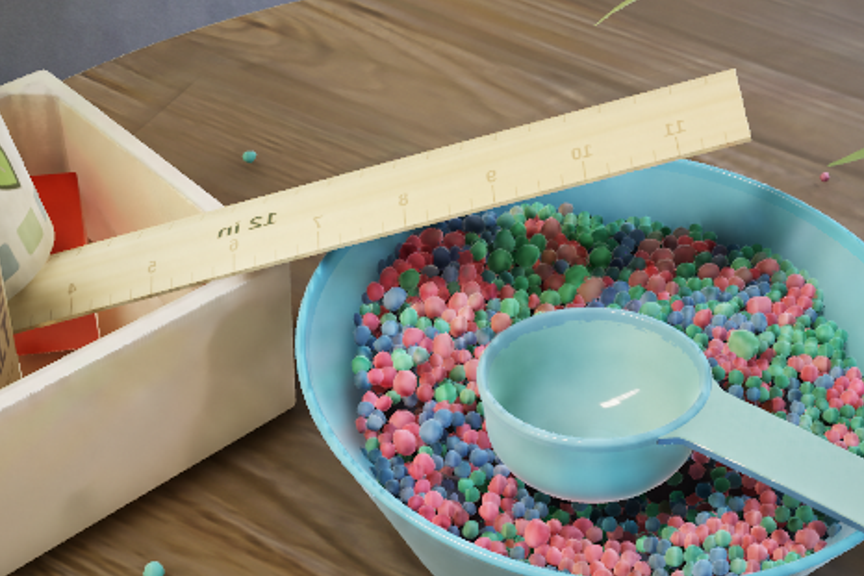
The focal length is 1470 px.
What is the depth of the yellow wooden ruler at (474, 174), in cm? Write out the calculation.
Physical span ~ 21.5 cm
Edges: (15, 295), (743, 104)
Span in pixels = sqrt((743 - 15)**2 + (295 - 104)**2) = 753 px
Depth = focal length * physical span / span in pixels = 1470 * 21.5 / 753 = 42.0 cm
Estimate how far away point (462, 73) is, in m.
0.61
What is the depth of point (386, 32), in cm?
63.0
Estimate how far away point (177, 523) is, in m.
0.43
